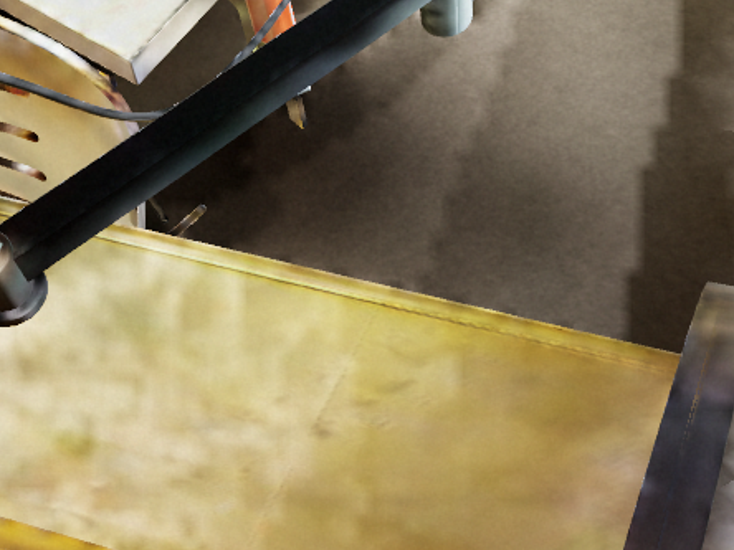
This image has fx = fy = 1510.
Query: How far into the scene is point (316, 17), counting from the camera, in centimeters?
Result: Around 67.2cm.
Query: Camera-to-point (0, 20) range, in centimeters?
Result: Around 100.2cm.
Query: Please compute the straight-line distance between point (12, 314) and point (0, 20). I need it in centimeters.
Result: Around 41.9cm.
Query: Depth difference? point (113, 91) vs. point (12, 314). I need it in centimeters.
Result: Around 33.4cm.
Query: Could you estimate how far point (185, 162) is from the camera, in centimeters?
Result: Around 65.5cm.
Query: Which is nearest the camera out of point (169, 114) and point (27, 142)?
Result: Point (169, 114).
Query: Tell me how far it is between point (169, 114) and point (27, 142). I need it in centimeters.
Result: Around 45.2cm.
